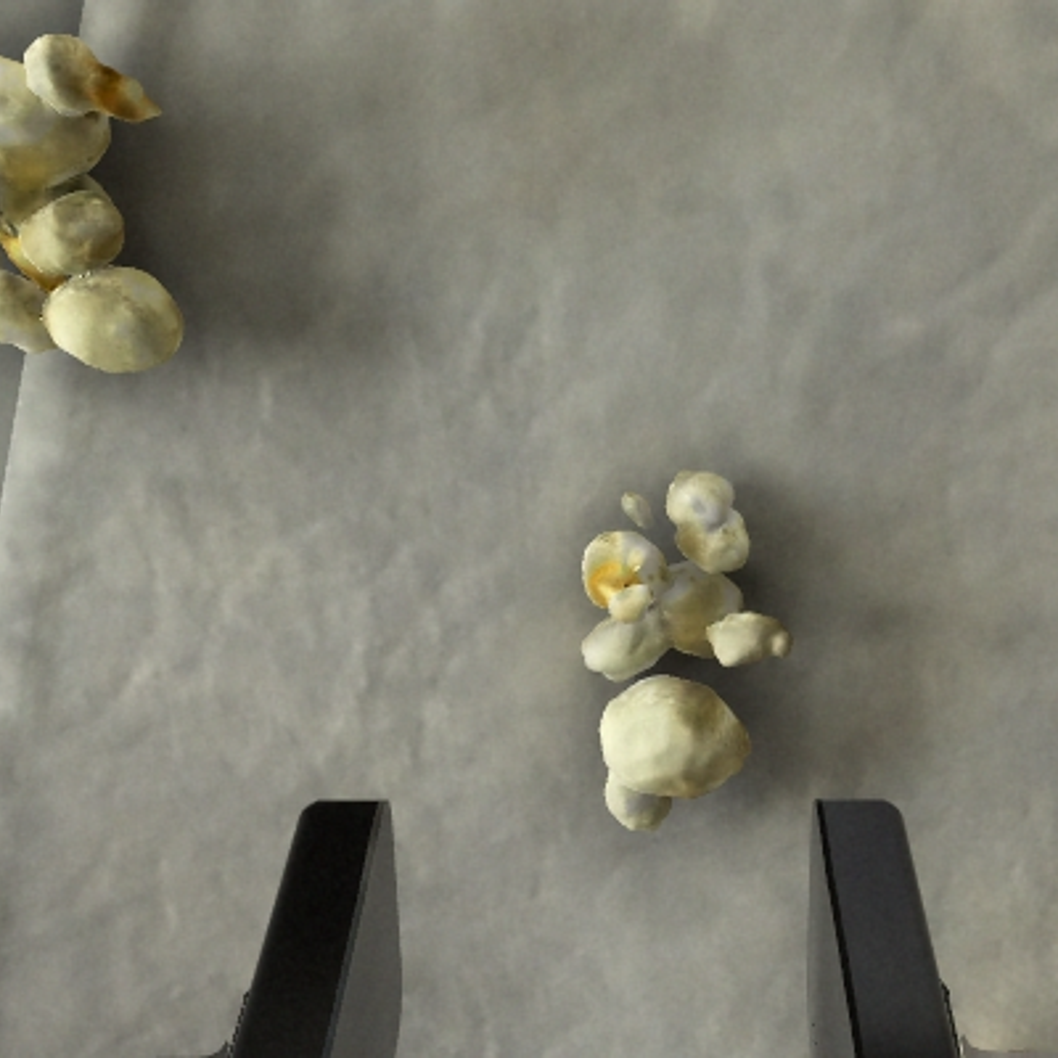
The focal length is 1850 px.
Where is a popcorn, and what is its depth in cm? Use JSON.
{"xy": [70, 104], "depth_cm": 16.4}
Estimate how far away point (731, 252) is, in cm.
18.7
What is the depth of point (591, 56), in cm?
17.8
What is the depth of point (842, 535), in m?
0.20
